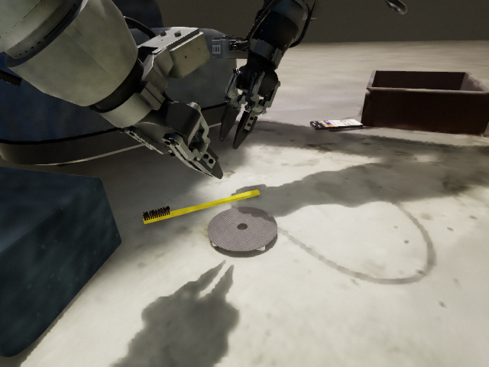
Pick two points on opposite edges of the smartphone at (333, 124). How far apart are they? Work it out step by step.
Physical size ≈ 14.2 cm
Edge pixels: (311, 125), (361, 123)
Size in the image = √((361 - 311)² + (125 - 123)²) = 50 px
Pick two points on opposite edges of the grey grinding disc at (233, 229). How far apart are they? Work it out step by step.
Physical size ≈ 10.4 cm
Edge pixels: (207, 229), (277, 229)
Size in the image = 277 - 207 = 70 px
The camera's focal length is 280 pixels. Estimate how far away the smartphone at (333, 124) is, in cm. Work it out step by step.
Depth = focal length × physical size / size in the image = 280 × 14.2 / 50 = 79.5 cm
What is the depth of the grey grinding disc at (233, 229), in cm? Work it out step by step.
Depth = focal length × physical size / size in the image = 280 × 10.4 / 70 = 41.6 cm
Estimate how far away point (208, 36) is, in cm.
63.4
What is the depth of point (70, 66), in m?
0.163
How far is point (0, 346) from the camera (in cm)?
26.1
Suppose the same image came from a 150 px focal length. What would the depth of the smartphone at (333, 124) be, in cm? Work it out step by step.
Depth = focal length × physical size / size in the image = 150 × 14.2 / 50 = 42.6 cm
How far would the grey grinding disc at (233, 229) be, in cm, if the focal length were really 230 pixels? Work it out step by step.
Depth = focal length × physical size / size in the image = 230 × 10.4 / 70 = 34.2 cm
